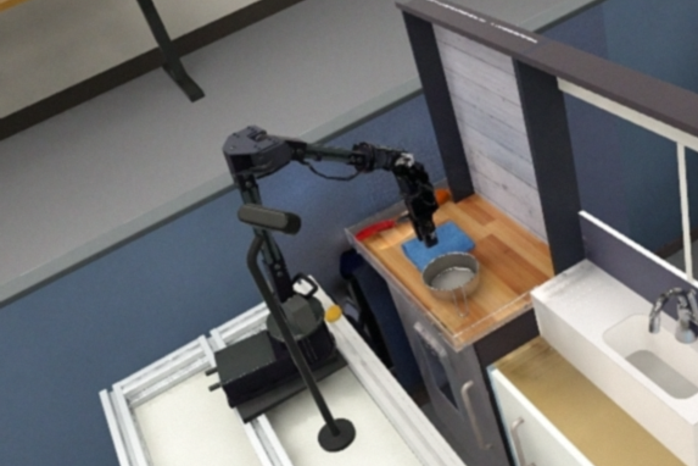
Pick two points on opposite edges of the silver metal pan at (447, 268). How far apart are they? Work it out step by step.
Physical size ≈ 10.1 cm
Opposite edges: (422, 271), (476, 289)
Size in pixels = √((476 - 422)² + (289 - 271)²) = 57 px
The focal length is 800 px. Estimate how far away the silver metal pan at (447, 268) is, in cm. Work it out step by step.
Distance from the camera = focal length · physical size / size in pixels = 800 · 10.1 / 57 = 141.8 cm
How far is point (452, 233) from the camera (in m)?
1.484
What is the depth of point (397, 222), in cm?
156.0
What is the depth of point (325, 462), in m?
1.204
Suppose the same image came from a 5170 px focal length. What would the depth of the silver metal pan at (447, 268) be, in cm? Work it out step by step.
Distance from the camera = focal length · physical size / size in pixels = 5170 · 10.1 / 57 = 916.1 cm
